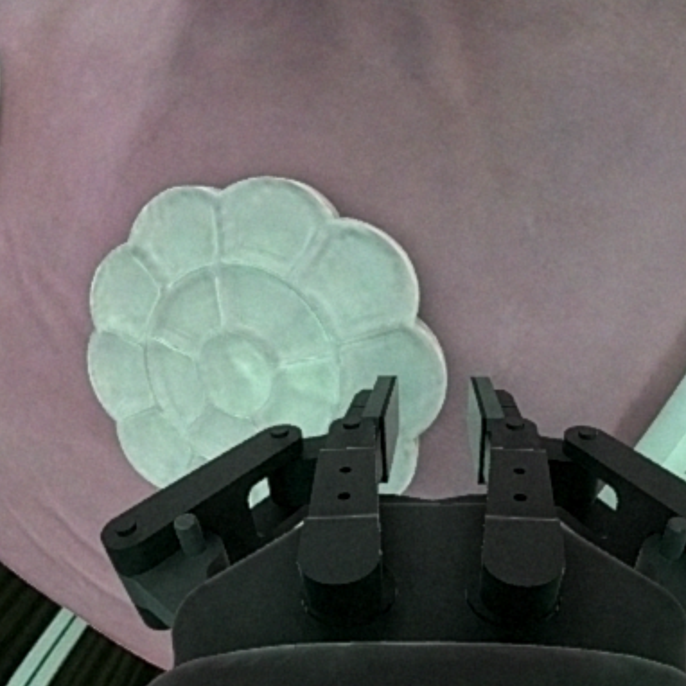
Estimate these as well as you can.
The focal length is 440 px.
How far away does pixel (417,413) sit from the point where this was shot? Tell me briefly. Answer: About 181mm from the camera.
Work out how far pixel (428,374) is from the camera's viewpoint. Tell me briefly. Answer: 175mm or so.
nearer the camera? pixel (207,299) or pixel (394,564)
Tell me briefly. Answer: Pixel (394,564), it seems.
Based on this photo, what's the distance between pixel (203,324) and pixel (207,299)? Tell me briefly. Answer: About 12mm apart.
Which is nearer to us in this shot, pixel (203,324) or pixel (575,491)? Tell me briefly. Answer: pixel (575,491)
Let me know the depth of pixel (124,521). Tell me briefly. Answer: Looks like 77mm.
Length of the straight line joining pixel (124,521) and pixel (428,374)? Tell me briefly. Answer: Looks like 128mm.
